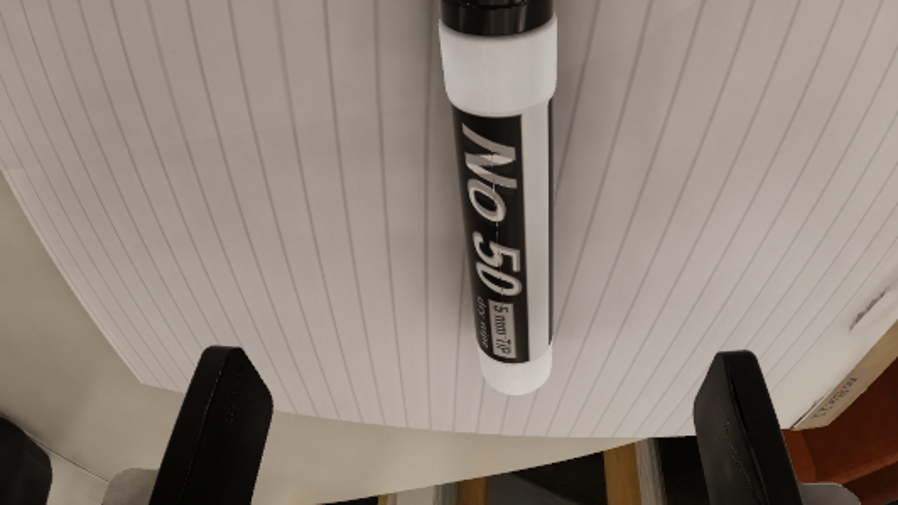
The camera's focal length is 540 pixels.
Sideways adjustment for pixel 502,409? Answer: right by 3 mm
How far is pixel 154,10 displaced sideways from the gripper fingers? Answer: left by 57 mm
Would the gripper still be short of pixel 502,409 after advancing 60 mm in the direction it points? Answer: no
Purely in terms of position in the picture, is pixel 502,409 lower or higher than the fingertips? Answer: lower
